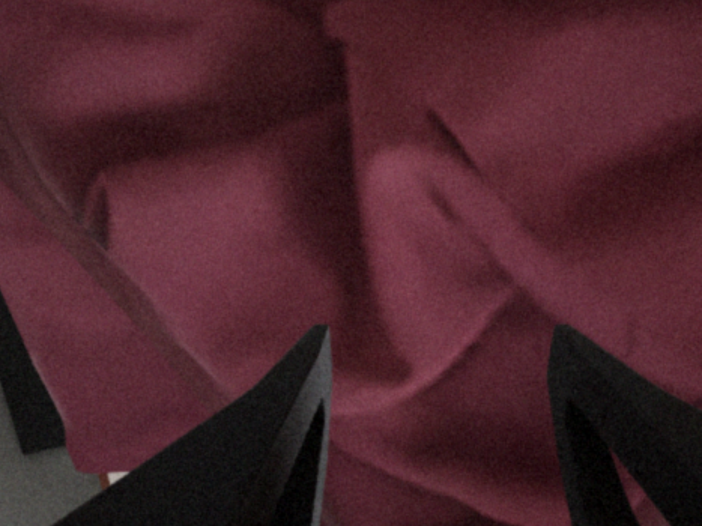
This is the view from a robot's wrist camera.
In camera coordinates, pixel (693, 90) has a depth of 148 millimeters.
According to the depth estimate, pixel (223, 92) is 149 millimeters from the camera.
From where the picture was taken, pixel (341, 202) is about 152 millimeters away.
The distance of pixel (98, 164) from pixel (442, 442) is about 106 millimeters.
